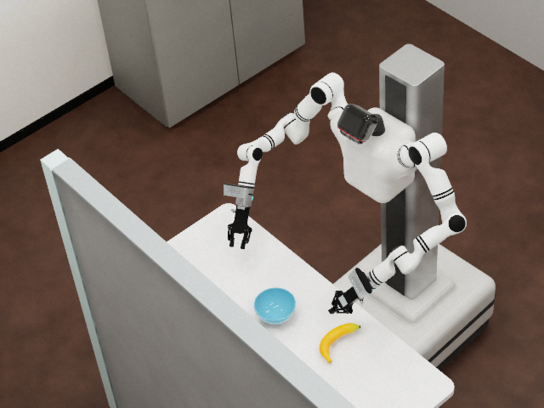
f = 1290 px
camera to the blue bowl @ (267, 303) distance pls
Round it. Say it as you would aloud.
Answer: Fifteen feet
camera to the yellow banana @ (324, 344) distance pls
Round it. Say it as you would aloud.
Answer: Fourteen feet
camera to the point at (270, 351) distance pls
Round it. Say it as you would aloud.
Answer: Twelve feet
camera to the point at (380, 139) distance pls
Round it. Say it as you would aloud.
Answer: Fourteen feet
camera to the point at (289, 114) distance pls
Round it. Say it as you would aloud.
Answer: Fifteen feet
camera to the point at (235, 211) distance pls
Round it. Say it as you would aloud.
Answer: Fifteen feet
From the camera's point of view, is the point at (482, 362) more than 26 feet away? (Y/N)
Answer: N
